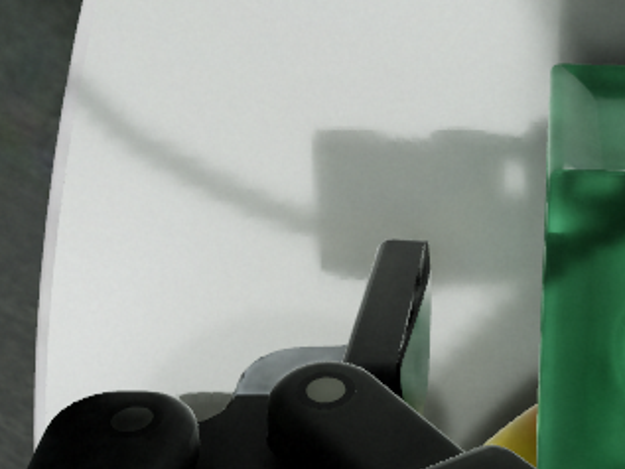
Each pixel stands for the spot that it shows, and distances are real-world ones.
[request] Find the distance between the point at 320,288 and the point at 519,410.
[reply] 0.05 meters
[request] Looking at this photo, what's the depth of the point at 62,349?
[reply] 0.23 meters
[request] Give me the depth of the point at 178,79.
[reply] 0.20 meters
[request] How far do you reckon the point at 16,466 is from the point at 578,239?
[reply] 1.16 meters
